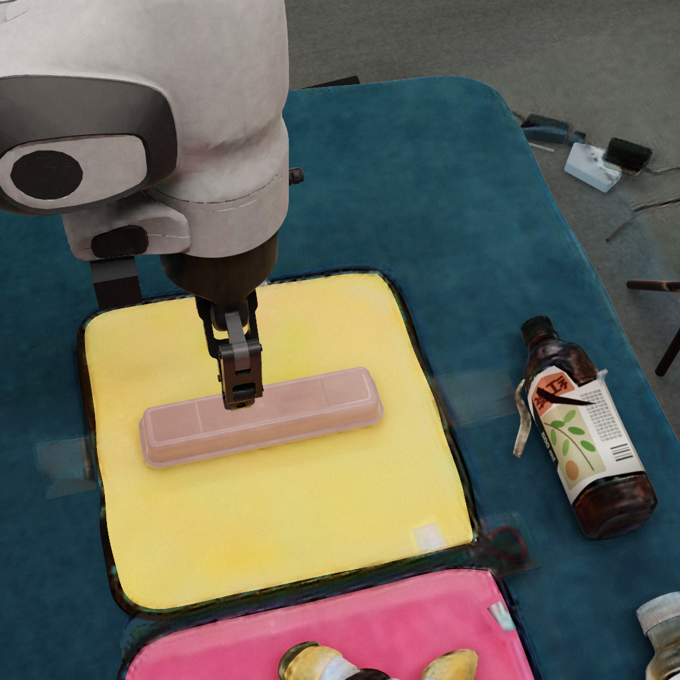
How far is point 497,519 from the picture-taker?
0.785 metres

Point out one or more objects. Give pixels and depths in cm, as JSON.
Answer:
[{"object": "white power strip", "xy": [601, 180], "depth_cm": 202.6}, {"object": "pink case", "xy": [188, 418], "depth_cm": 79.6}, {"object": "dark brown bottle", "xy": [589, 425], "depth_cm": 77.8}]

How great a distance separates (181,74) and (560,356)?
1.528 ft

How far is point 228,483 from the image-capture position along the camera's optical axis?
794 mm

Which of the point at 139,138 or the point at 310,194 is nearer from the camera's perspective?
the point at 139,138

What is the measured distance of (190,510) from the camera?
2.554 feet

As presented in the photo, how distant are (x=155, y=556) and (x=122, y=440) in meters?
0.108

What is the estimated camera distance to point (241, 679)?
0.704 metres

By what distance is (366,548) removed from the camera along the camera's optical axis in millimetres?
766

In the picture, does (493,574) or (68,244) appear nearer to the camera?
(493,574)

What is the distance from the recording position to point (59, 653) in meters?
0.712

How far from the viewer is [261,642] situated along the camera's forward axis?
72.0cm

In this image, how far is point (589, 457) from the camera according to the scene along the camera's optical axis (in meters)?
0.763

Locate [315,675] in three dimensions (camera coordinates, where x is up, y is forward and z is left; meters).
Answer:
(-0.227, 0.664, 0.017)

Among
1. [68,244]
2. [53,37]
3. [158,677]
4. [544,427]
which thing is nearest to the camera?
[53,37]

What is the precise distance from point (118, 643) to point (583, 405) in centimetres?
40.2

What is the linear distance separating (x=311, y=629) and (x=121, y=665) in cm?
14.0

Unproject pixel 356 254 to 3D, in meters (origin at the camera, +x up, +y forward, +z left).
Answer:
(0.083, 0.945, -0.016)
